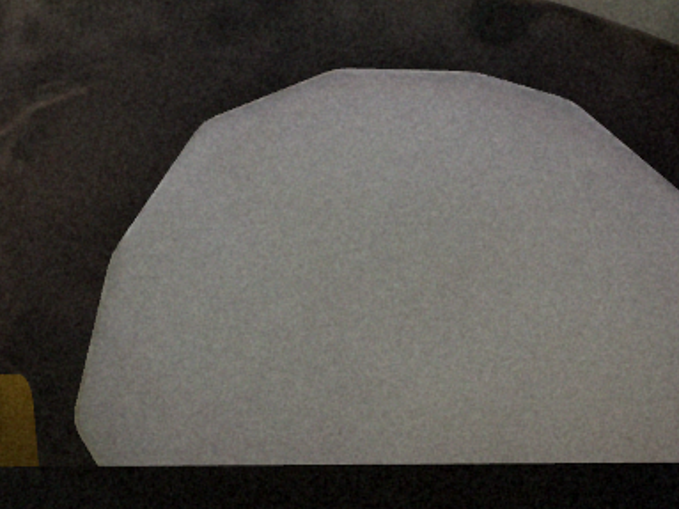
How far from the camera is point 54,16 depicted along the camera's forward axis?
15.7cm

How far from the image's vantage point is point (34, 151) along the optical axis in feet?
0.490

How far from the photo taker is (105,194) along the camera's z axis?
146 millimetres

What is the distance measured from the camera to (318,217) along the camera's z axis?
0.328 feet

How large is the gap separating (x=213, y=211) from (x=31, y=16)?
7.0 centimetres

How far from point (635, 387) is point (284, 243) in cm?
3.3

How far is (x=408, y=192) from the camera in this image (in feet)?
0.331

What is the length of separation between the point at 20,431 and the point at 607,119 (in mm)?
82

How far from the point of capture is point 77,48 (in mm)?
155

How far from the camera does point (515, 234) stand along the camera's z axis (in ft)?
0.325

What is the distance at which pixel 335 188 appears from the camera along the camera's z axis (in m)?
0.101

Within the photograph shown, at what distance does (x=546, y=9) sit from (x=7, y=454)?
91 millimetres

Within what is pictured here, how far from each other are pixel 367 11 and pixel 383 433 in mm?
78

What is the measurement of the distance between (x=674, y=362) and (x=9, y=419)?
0.200ft

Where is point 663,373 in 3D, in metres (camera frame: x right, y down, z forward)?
(0.027, 0.010, 0.094)

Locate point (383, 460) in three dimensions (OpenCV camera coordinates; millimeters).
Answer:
(4, 17, 92)

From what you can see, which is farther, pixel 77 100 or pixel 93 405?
pixel 77 100

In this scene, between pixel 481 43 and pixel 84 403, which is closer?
pixel 84 403

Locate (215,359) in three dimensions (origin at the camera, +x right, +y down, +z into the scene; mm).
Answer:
(-10, 9, 95)

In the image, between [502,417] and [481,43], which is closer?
[502,417]

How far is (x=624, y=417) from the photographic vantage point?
0.304 feet
